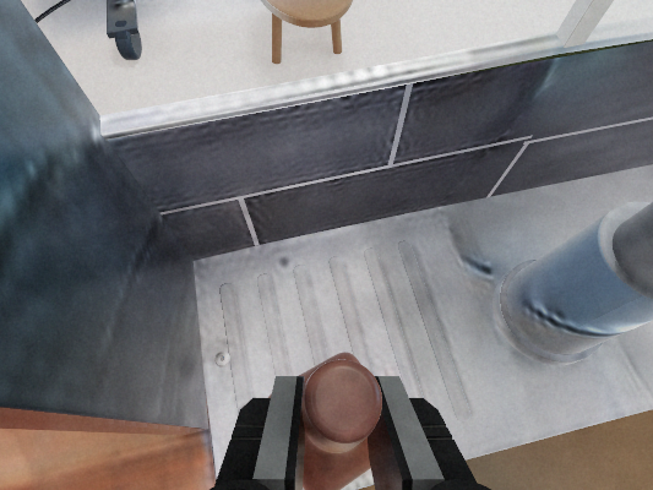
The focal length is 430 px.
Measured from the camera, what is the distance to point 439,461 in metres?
0.08

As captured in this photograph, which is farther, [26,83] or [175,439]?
[175,439]

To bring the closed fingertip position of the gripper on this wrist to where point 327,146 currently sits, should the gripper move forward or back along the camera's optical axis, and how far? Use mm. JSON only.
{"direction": "forward", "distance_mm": 59}

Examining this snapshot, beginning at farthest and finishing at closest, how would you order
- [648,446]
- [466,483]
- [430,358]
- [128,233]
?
1. [648,446]
2. [430,358]
3. [128,233]
4. [466,483]

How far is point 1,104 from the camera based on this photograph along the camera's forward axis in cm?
7.8

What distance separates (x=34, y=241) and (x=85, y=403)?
33mm

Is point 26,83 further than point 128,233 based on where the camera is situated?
No

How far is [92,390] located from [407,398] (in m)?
0.07

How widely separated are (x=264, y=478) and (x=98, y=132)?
10.5cm

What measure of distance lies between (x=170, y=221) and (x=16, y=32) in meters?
0.10

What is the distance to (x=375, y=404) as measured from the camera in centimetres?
7.7

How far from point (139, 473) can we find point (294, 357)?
79 millimetres

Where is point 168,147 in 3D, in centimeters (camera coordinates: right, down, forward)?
(-5.1, -3.2, 13.7)

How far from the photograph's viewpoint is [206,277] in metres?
0.21

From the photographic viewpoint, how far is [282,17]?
0.80 meters

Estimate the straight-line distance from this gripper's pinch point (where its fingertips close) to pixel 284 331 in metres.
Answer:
0.10

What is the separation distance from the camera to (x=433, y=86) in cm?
14.2

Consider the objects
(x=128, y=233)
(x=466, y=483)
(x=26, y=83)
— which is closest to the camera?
(x=466, y=483)

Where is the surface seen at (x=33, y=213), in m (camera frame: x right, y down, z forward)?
(-0.056, -0.006, 0.080)

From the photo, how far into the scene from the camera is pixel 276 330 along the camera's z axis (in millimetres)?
199

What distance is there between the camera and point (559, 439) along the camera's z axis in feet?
0.90

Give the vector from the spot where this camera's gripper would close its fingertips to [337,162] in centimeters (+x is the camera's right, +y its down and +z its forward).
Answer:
(0.2, -7.5, 7.0)

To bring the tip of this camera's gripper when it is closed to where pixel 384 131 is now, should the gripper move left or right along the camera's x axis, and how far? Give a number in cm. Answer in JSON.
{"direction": "right", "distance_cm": 1.9}

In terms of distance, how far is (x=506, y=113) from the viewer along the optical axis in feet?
0.55

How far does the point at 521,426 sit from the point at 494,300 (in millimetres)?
56

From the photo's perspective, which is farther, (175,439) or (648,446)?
(648,446)

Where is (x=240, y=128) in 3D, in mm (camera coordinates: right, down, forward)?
(-28, -38, 137)
